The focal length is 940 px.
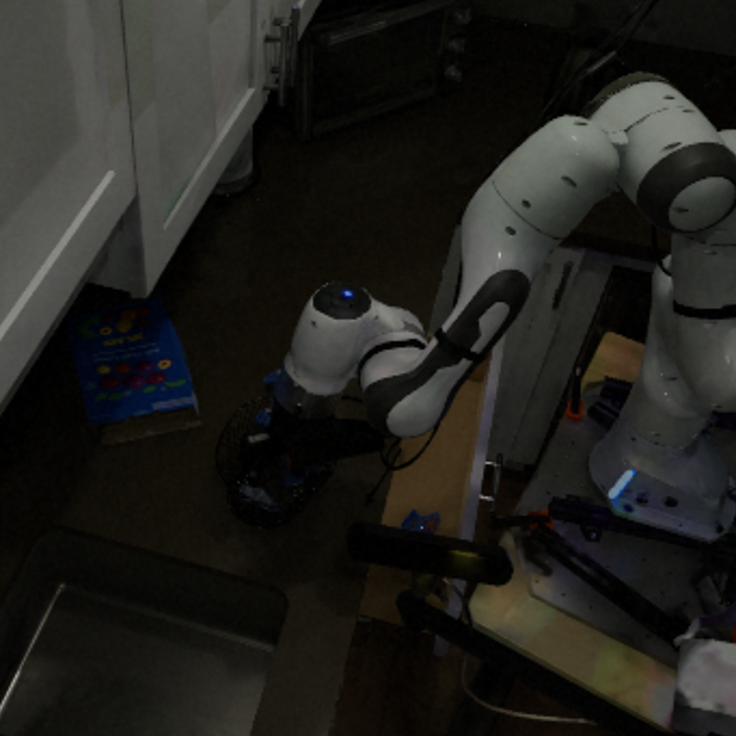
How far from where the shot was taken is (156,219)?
103.7 cm

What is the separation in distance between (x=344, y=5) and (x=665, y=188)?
1152 millimetres

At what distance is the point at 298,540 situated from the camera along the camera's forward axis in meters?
1.395

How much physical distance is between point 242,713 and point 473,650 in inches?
19.70

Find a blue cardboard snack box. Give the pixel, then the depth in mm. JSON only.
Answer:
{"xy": [141, 385], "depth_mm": 1481}

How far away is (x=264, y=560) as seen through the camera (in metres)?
1.367

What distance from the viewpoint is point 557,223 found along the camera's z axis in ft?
3.429

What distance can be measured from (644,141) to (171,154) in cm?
51.5

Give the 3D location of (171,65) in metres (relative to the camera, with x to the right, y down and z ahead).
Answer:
(-0.211, -0.325, 0.980)

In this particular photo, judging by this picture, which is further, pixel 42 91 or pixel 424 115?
pixel 424 115

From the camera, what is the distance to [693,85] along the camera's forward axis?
234.1cm

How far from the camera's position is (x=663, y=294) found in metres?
1.322

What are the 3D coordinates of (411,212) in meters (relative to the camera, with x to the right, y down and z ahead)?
(0.086, -0.322, 1.944)

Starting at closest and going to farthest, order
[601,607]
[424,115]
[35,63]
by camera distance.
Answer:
[35,63], [601,607], [424,115]

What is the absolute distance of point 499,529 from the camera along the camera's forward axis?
149.3cm

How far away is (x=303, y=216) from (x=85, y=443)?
69.0cm

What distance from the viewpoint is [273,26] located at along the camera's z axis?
1.322 metres
